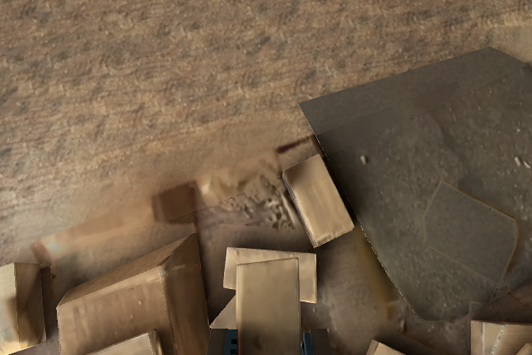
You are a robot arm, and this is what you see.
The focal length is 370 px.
Query: the 3d offset from hand to the dark grey sheet located at (474,154) in hand frame
Measure in centimeters.
Result: right by 12.5 / up by 3.0 / forward by 11.6
Query: Is the small block located at (20,286) right of the gripper or left of it?
Result: left
Query: Question for the scene: gripper goes 10 centimeters ahead in its facing direction — is the small block located at (20,286) still beyond it?
Result: No
